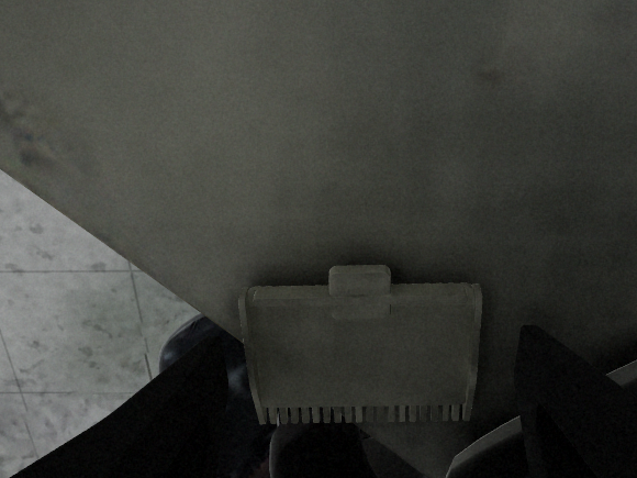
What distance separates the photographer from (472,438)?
0.466ft

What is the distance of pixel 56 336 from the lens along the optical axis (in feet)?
4.711

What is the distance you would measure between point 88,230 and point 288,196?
0.041 m

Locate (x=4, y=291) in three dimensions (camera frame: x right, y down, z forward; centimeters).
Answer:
(-69.0, 11.4, 138.5)

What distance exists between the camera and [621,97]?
10.1cm

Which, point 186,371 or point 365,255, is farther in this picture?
point 365,255

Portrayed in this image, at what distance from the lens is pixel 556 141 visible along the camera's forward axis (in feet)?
0.346

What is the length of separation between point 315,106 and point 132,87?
3.3cm

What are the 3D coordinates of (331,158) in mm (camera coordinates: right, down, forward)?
(3, -15, 111)

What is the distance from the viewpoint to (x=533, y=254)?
117mm

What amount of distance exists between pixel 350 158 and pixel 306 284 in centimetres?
2.9

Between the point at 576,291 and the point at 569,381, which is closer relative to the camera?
the point at 569,381

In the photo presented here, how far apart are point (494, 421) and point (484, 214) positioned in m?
0.055

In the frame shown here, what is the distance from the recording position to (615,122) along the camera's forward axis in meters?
0.103

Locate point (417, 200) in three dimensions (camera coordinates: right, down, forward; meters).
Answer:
(0.020, -0.008, 0.113)

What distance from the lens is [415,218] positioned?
11.5 cm

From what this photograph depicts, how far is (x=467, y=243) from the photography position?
4.61 inches

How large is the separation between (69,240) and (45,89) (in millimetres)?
1290

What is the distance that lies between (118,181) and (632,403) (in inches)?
3.75

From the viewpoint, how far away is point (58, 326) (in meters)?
1.422

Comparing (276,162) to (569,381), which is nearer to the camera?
(569,381)
